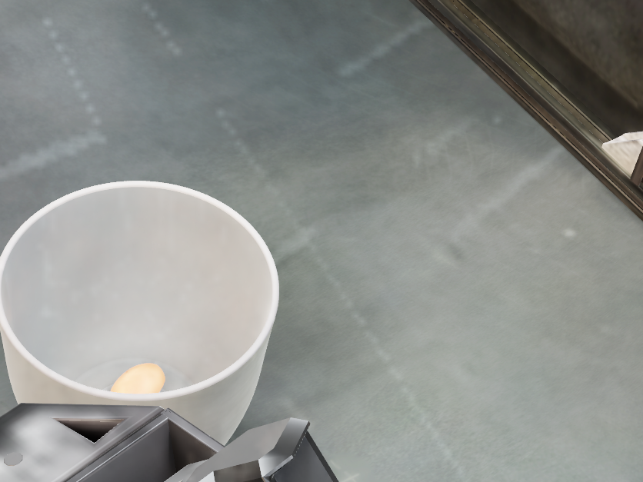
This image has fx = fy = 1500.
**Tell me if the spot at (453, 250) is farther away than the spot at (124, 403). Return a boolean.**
True

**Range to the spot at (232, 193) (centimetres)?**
85.5 cm.

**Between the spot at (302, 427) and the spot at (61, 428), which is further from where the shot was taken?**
The spot at (61, 428).

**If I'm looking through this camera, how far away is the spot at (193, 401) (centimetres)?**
63.1 cm.

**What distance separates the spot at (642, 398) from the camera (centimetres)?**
79.1 cm.

